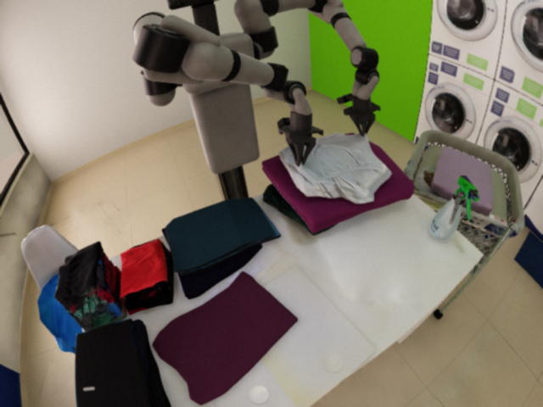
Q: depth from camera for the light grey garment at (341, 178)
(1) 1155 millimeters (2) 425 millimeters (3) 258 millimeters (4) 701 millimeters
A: (4)
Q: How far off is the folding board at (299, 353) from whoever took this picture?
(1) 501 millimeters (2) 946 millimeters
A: (1)
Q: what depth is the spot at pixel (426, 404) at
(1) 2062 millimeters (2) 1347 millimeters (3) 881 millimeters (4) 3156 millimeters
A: (3)
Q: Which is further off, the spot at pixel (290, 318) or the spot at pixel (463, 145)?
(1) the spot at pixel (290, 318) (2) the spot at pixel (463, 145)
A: (2)
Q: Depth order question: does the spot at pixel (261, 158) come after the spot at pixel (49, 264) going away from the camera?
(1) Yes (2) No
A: (1)
